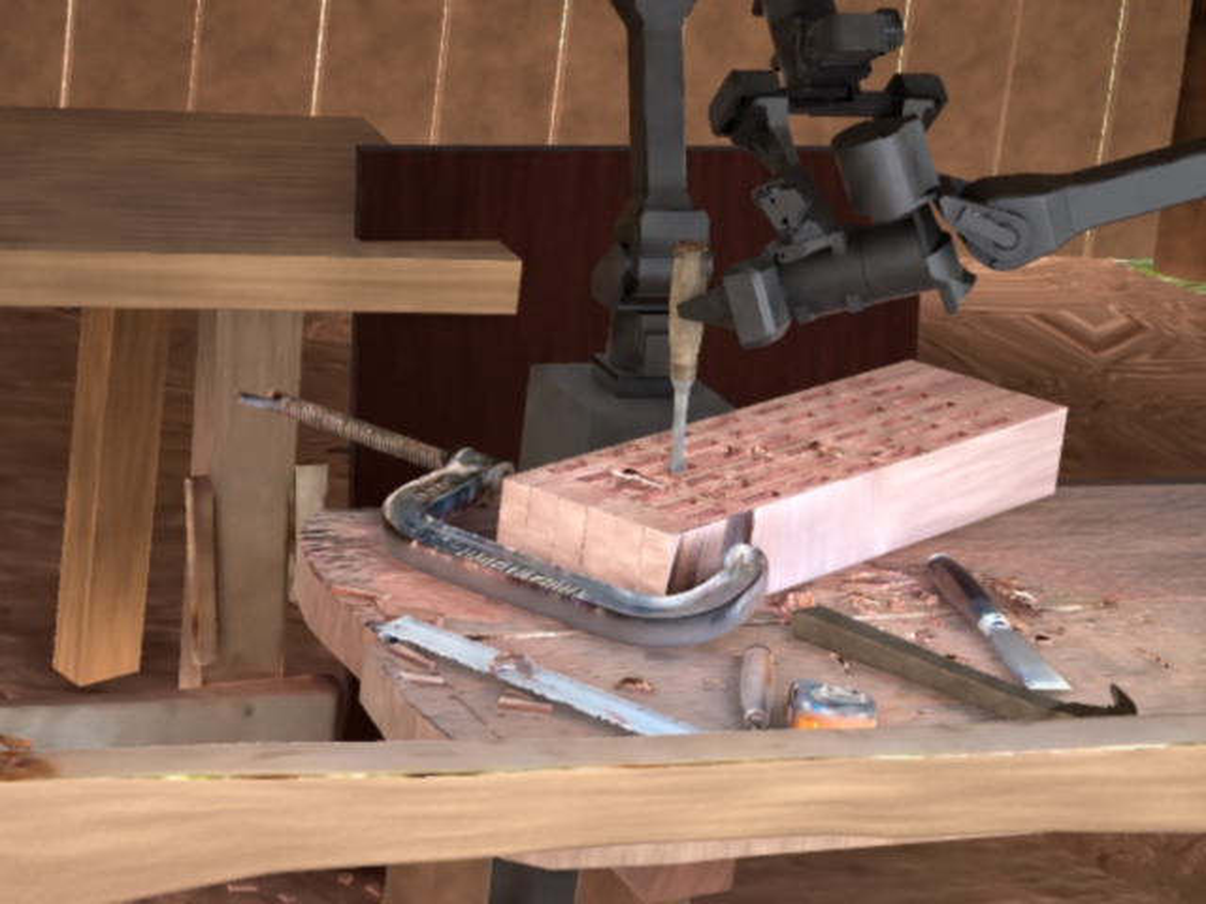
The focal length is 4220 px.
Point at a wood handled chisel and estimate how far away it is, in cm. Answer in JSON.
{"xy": [690, 283], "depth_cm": 316.9}
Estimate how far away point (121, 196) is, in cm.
425.1
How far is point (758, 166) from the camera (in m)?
4.38
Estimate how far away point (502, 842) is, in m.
2.52
